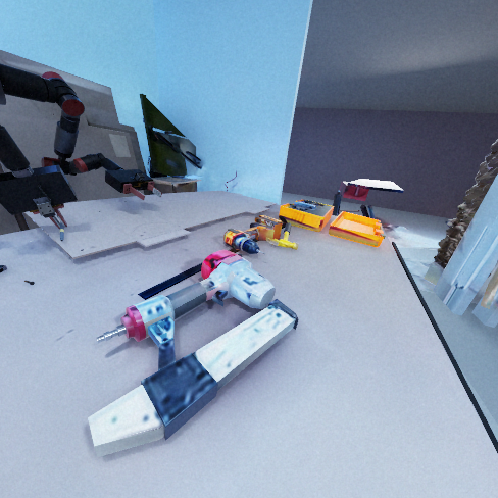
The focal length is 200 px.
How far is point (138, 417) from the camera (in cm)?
21.1
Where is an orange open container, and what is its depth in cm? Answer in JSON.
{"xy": [344, 226], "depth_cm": 106.5}
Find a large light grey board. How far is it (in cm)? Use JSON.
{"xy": [127, 216], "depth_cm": 78.7}
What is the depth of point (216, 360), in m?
0.28
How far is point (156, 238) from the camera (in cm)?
66.8
